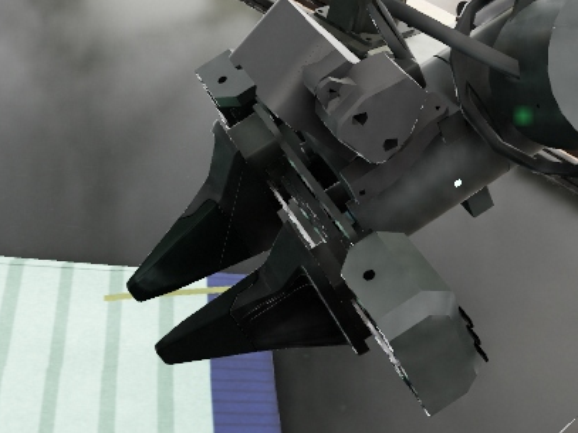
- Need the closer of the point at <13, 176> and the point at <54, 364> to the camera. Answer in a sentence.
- The closer one is the point at <54, 364>.
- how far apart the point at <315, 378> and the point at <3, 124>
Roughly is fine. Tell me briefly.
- Straight line: 0.29 m.
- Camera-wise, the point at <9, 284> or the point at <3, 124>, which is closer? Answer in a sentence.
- The closer one is the point at <9, 284>.
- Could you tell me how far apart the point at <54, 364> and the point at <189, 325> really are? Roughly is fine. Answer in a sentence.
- My estimate is 0.13 m.
